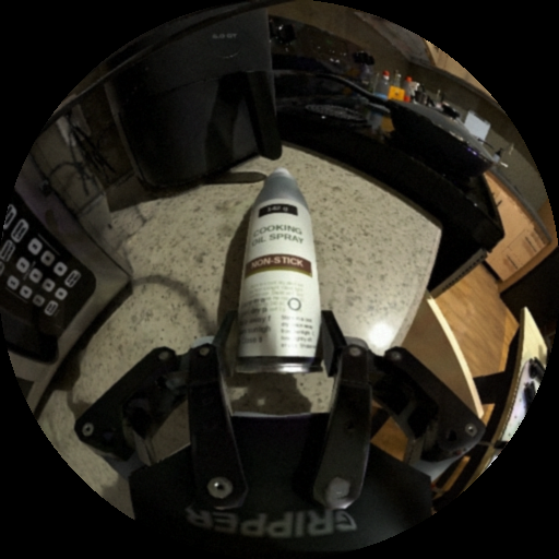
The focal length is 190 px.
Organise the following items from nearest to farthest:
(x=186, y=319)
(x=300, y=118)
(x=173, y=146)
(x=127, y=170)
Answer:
(x=186, y=319)
(x=173, y=146)
(x=300, y=118)
(x=127, y=170)

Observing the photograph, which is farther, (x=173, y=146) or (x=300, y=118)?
(x=300, y=118)

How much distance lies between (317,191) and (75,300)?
29.9 centimetres

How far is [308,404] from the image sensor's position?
0.12 meters

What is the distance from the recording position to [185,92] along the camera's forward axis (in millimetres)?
129

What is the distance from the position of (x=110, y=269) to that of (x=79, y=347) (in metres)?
0.13

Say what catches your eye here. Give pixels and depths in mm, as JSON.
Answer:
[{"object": "lidded pan", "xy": [415, 109], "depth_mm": 175}, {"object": "black pan", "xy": [429, 133], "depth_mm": 180}, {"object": "fryer basket", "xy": [167, 122], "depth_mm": 151}, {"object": "white oil spray can", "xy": [270, 312], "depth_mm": 97}]

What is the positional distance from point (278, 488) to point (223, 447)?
0.02 metres

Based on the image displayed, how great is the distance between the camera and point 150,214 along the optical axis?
22.9 cm

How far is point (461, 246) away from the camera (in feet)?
0.72

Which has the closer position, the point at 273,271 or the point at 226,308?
the point at 273,271

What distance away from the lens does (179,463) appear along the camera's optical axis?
3.1 centimetres

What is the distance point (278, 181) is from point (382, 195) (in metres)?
0.18

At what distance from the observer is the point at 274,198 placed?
0.460 feet

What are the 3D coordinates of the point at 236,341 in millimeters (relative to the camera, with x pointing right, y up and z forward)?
(-24, -35, 103)

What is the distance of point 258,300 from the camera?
0.10 m

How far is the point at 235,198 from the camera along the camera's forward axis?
0.770ft

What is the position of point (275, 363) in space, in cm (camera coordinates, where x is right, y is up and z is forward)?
(-0.2, -3.9, 8.6)
